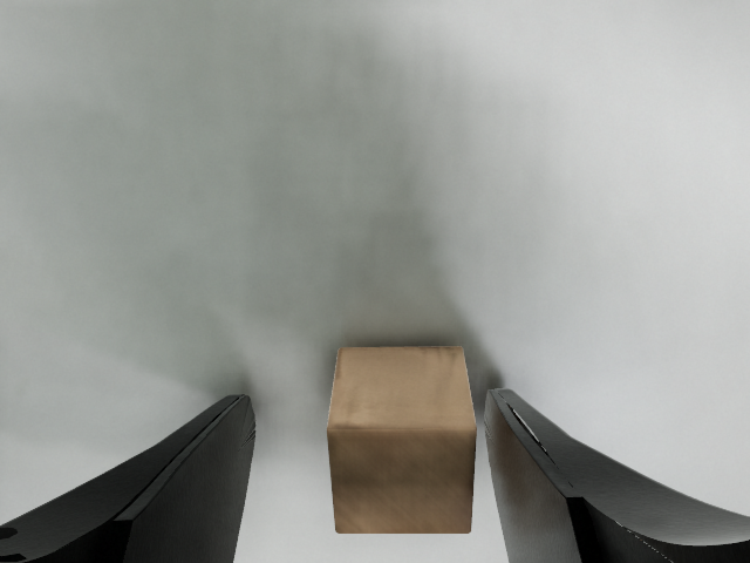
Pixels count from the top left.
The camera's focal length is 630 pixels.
Input: The distance from the gripper fingertips to the surface at (515, 133) is what? Report lengths in inches.
Output: 2.5
Input: Would you say the surface at (216, 297) is less than 1 inch from the gripper's fingertips?
Output: No
Input: If you want to line up with the surface at (688, 310), is it a left or a right move?
Output: right
Input: Determine the axial distance between the fingertips and the surface at (688, 310). Report lengths in inches.
Output: 0.4
